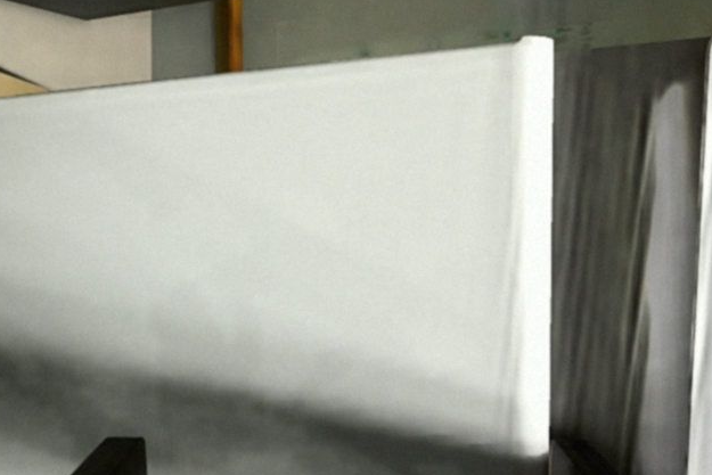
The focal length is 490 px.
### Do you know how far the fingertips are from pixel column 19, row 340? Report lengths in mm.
85 mm

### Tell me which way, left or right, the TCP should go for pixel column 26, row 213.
left

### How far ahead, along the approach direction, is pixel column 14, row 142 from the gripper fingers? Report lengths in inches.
0.3 in

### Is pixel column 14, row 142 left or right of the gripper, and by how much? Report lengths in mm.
77 mm left

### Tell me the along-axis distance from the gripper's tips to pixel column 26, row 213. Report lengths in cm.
0.6 cm

